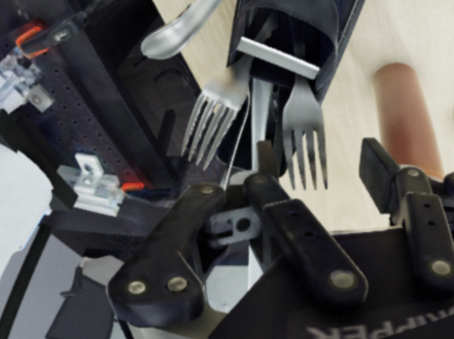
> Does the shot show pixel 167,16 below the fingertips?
No
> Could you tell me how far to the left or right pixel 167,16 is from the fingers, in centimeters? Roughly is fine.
11 cm to the left
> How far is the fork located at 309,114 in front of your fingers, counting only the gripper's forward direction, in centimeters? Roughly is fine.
4 cm
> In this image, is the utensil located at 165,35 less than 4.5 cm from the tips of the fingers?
No
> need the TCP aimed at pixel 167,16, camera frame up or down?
Up
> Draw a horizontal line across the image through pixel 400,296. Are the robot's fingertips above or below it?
Above
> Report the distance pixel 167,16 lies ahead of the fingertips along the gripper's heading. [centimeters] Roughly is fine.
18 cm
